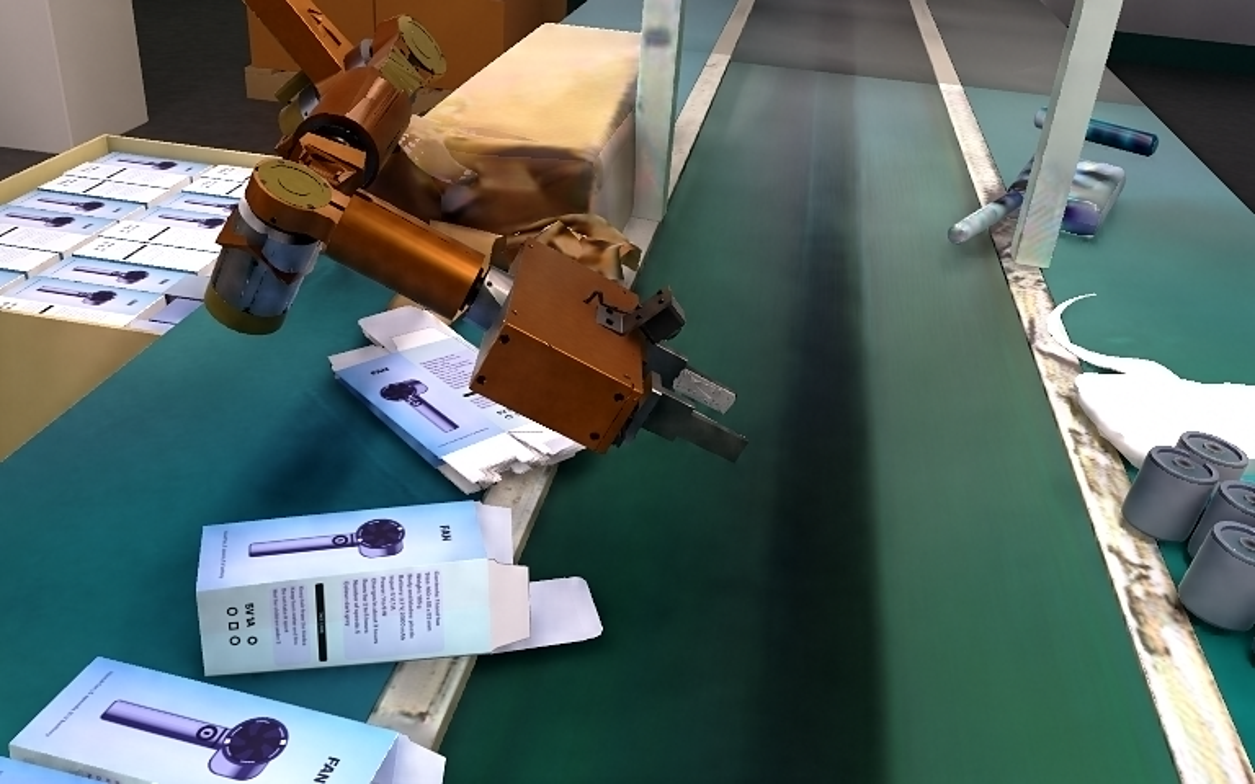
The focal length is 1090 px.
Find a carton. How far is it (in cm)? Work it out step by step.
Pixel: (473, 601)
Edge pixels: (197, 602), (529, 572)
Span in pixels = sqrt((529 - 197)**2 + (602 - 572)**2) = 333 px
Physical span ~ 18.2 cm
Depth = focal length * physical span / span in pixels = 1090 * 18.2 / 333 = 59.6 cm
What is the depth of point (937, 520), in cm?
81.8
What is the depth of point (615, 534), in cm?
77.2
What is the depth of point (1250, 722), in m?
0.651
